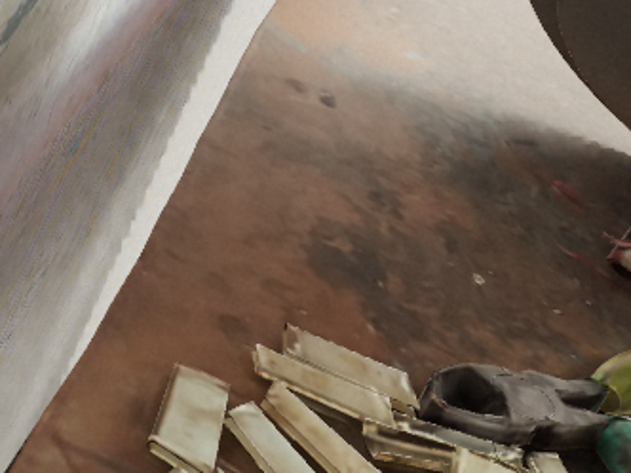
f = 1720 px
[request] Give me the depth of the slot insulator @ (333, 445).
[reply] Roughly 44.8 centimetres from the viewpoint.
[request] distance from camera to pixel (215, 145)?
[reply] 57.3 centimetres or so.
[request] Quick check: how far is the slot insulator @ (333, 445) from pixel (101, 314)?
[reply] They're about 92.4 centimetres apart.
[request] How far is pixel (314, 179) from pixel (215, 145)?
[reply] It's about 3.6 centimetres.
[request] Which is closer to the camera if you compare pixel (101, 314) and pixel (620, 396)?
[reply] That would be pixel (620, 396).
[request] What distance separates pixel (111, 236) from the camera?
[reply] Looks like 111.7 centimetres.
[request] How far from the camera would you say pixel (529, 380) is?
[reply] Close to 50.6 centimetres.
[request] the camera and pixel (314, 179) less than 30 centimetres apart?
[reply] no
